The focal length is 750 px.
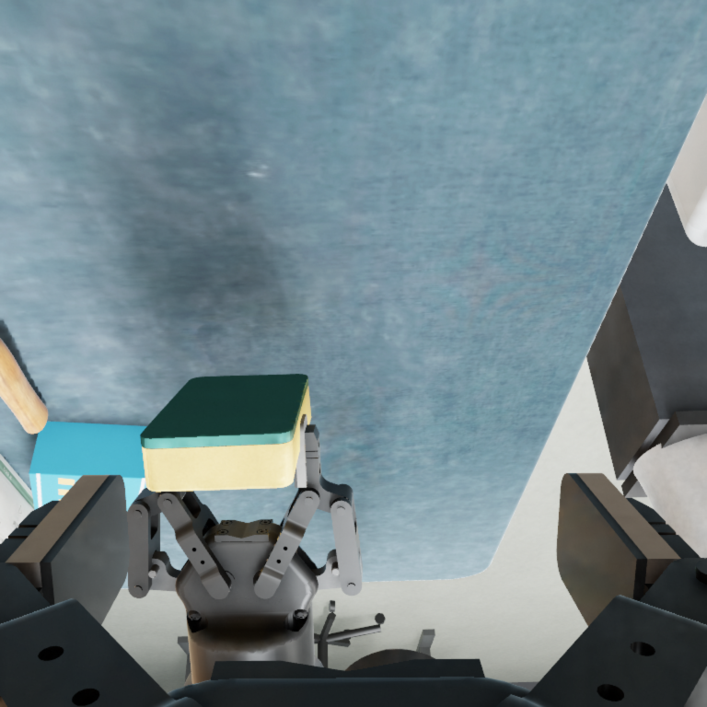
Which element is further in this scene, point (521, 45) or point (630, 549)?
point (521, 45)

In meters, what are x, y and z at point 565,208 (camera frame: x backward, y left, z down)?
(-0.474, -0.135, -0.092)

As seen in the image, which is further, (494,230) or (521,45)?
(494,230)

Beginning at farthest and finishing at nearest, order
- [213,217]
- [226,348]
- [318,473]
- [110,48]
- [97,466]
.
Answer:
[97,466] → [226,348] → [213,217] → [318,473] → [110,48]

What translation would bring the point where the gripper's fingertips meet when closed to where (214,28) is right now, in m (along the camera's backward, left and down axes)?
(-0.211, 0.066, -0.190)

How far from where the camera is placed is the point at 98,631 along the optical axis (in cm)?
8.1

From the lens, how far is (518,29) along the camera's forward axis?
0.370 metres

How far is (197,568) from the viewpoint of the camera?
0.425 meters

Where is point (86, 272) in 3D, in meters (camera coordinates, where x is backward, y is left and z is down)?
(-0.512, 0.184, -0.055)

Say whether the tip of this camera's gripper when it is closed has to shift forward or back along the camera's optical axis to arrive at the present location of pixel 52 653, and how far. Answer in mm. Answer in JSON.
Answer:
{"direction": "back", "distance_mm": 75}

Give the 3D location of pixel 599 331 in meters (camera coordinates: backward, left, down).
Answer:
(-0.876, -0.289, -0.025)

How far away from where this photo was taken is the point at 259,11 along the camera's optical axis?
0.358 meters

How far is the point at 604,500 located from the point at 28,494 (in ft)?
2.556

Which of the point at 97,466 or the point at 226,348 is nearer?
the point at 226,348

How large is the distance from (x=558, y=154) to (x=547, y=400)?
29.4cm

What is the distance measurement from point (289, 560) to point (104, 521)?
0.993ft

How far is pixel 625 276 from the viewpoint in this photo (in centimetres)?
81.6

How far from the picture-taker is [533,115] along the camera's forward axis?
0.413 metres

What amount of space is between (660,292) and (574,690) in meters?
0.801

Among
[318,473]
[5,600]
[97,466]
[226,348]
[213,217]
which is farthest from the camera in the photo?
[97,466]

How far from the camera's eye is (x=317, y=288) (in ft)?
1.750

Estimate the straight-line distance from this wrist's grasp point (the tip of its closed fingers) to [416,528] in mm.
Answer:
807

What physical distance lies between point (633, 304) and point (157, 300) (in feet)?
1.670

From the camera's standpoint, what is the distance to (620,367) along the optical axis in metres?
0.812

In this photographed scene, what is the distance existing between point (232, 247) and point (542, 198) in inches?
7.97

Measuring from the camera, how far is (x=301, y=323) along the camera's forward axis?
0.568 m

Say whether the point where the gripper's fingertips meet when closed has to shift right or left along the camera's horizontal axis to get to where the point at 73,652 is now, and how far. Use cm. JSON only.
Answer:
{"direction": "left", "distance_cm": 2.7}
